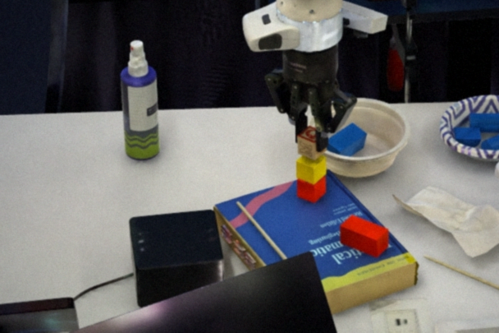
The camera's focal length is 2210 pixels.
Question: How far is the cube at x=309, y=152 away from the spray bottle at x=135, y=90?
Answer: 29 cm

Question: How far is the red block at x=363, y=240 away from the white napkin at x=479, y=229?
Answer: 19 cm

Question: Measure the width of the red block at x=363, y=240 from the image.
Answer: 4 cm

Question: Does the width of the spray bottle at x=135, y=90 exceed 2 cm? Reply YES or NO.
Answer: YES

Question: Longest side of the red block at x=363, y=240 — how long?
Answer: 7 cm

